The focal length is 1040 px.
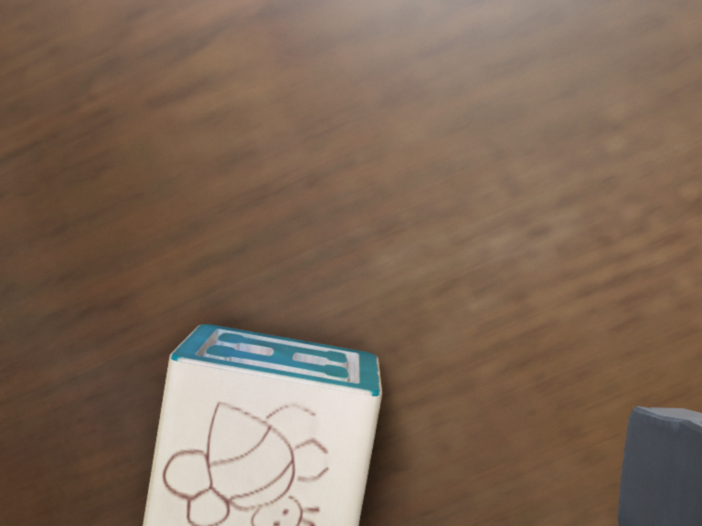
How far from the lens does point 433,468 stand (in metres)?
0.174

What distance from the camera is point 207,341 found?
15.6cm

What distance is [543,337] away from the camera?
17.2cm

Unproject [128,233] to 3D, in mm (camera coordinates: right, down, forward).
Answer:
(-37, -5, 170)

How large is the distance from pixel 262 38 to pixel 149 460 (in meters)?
0.072

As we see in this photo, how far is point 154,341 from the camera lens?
172 millimetres

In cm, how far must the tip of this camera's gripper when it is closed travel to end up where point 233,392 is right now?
4.2

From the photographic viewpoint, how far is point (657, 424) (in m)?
0.092

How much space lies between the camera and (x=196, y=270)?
0.560ft

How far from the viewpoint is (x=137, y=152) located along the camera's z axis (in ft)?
0.554

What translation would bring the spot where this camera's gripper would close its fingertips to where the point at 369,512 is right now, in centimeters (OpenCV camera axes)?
(1.2, 2.1, 7.4)

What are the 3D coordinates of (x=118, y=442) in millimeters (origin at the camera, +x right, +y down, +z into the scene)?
(-39, 30, 174)

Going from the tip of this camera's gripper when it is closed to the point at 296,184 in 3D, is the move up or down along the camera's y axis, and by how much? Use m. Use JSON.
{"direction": "up", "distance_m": 0.033}

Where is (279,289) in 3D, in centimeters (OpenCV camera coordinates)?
(-1.2, 0.4, 17.1)

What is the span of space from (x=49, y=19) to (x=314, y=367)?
72mm

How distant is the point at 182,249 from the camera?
170 mm

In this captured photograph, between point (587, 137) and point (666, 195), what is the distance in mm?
16

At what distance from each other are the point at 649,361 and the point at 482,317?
28 mm

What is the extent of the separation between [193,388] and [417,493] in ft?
0.166

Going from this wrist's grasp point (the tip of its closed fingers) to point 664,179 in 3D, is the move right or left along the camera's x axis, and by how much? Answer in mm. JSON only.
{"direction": "right", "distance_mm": 59}

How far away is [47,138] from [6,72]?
1.3 centimetres

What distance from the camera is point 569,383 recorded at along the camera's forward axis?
0.172 metres
